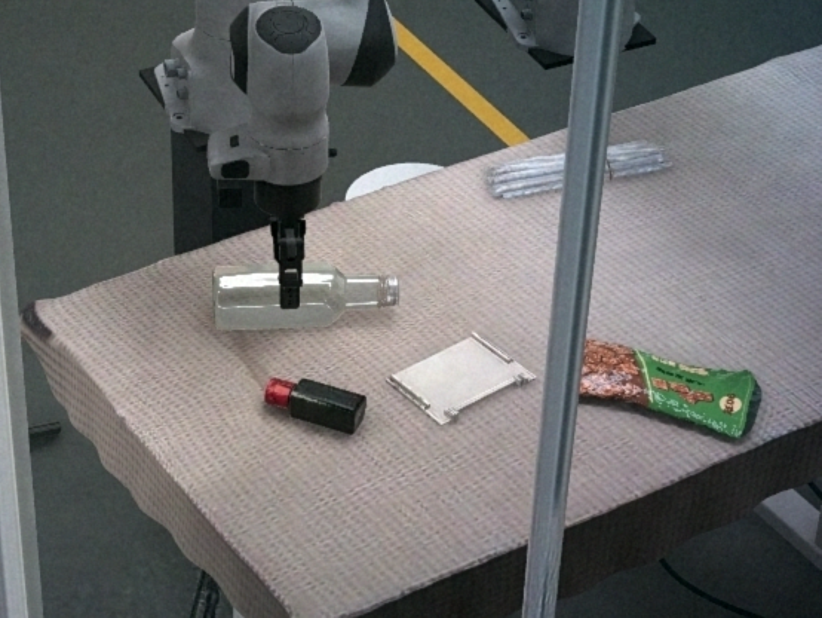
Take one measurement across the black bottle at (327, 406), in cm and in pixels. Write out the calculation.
Actual span ≈ 8.3 cm
Edge pixels: (289, 395), (363, 416)
Span in pixels = √((363 - 289)² + (416 - 395)²) = 77 px
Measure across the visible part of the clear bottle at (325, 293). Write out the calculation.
Actual span ≈ 20.3 cm
Edge pixels: (212, 298), (390, 291)
Span in pixels = √((390 - 212)² + (298 - 291)²) = 178 px
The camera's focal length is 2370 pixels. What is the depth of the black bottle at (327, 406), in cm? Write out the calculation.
Distance from the camera = focal length · actual span / span in pixels = 2370 · 8.3 / 77 = 255.5 cm
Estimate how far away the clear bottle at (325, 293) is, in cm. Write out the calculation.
Distance from the camera = focal length · actual span / span in pixels = 2370 · 20.3 / 178 = 270.3 cm
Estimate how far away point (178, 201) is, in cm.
316.4
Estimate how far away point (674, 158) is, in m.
2.98
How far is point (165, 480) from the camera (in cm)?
251.4
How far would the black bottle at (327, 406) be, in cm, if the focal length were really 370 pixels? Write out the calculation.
Distance from the camera = focal length · actual span / span in pixels = 370 · 8.3 / 77 = 39.9 cm
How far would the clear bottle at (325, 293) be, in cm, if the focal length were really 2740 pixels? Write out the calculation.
Distance from the camera = focal length · actual span / span in pixels = 2740 · 20.3 / 178 = 312.5 cm
